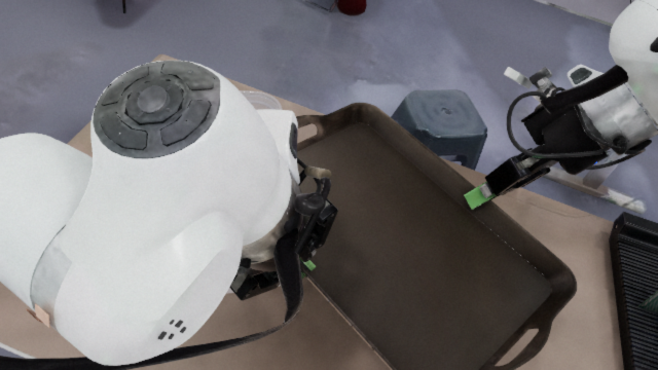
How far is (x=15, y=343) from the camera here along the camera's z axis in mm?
652

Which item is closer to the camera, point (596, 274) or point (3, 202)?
point (3, 202)

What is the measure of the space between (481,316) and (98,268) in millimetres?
466

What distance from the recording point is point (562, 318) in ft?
2.758

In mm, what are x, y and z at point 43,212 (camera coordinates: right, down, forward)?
(-163, 16, 311)

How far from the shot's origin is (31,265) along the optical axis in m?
0.304

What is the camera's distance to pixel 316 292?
30.81 inches

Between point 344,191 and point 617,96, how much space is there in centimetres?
33.5

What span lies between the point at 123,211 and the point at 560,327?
73.9 centimetres

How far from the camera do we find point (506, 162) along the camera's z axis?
0.646 m

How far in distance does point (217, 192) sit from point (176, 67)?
74 mm

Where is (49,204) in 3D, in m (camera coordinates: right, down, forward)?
(-0.161, 0.011, 0.313)

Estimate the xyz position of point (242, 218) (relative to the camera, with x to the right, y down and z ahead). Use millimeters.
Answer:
(-55, 21, 344)

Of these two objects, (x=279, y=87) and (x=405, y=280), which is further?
(x=279, y=87)

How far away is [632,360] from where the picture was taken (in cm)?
78.6

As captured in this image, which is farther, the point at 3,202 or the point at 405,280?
the point at 405,280

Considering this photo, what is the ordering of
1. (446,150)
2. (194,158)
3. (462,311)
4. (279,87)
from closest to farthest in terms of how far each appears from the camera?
(194,158) < (462,311) < (446,150) < (279,87)

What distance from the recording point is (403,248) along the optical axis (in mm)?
672

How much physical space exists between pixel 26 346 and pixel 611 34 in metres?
0.727

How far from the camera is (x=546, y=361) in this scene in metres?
0.784

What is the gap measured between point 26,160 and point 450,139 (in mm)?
1603

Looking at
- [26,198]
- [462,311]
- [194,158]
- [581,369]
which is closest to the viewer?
[194,158]

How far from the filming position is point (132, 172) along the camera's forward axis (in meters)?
0.279
